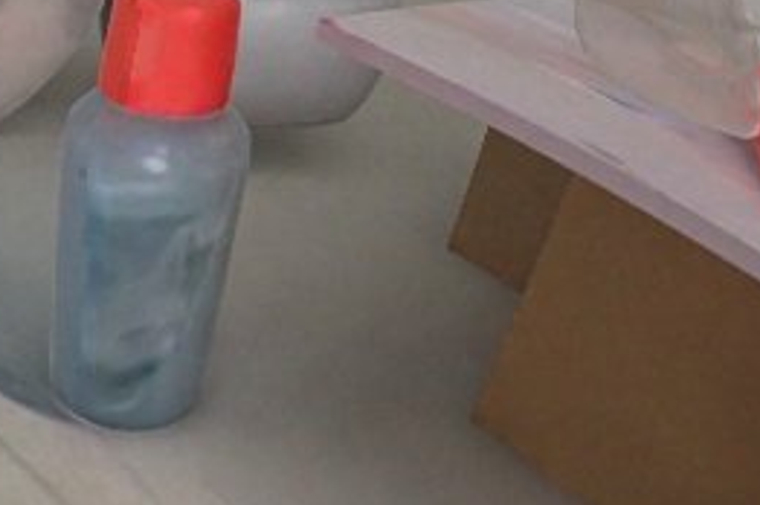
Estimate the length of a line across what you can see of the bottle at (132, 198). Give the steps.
Actual size ~ 14.9 cm
Opposite edges: (58, 192), (240, 207)
Apparent size = sqrt((240 - 58)**2 + (207 - 192)**2) = 183 px
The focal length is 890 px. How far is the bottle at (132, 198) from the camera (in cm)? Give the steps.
Distance = focal length * actual size / apparent size = 890 * 14.9 / 183 = 72.5 cm
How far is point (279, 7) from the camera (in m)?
1.103
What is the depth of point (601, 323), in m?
0.783
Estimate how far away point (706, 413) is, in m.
0.738
